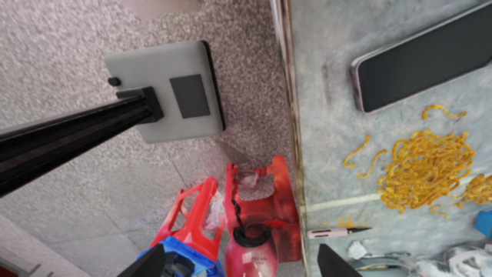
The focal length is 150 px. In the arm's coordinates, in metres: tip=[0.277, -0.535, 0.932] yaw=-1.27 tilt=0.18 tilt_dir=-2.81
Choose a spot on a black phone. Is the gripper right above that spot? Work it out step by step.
Black phone: pixel (448, 53)
Spot straight below the gripper: (244, 83)
Offset right in the image ≈ 0.254 m
Offset up in the image ≈ 0.111 m
Image right, in the arm's axes = (cos(yaw), sin(yaw)) = (cos(-1.27), sin(-1.27)) = (0.296, -0.955)
Image up, in the arm's axes = (-sin(yaw), cos(yaw)) = (0.955, 0.296)
Move = offset right · image right + offset up · image up = 0.254 · (0.296, -0.955) + 0.111 · (0.955, 0.296) = (0.181, -0.210) m
New position = tip + move = (0.277, -0.535) + (0.181, -0.210) = (0.458, -0.745) m
Length of the move = √(0.181² + (-0.210)²) = 0.277 m
Lined up (within 0.02 m)? 0.277 ≥ 0.02, so no
